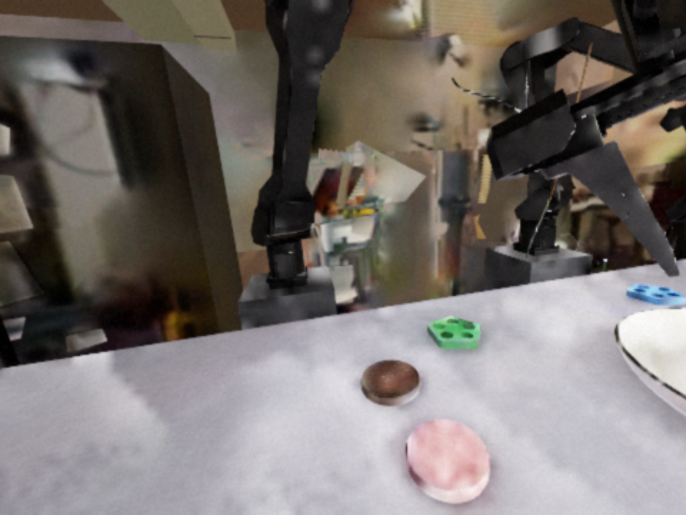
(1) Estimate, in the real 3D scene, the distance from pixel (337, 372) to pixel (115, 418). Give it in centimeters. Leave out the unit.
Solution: 16.0
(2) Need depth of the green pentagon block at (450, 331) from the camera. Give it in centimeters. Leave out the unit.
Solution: 27.4
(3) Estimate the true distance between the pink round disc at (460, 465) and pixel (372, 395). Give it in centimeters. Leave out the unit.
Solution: 7.4
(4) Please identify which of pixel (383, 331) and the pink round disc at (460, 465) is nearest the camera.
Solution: pink round disc at (460, 465)
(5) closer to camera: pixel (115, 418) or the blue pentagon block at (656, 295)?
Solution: pixel (115, 418)
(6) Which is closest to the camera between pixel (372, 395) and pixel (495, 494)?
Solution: pixel (495, 494)
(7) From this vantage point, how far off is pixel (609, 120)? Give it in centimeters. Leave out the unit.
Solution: 12.3
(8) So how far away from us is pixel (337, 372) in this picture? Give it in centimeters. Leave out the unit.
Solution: 24.7
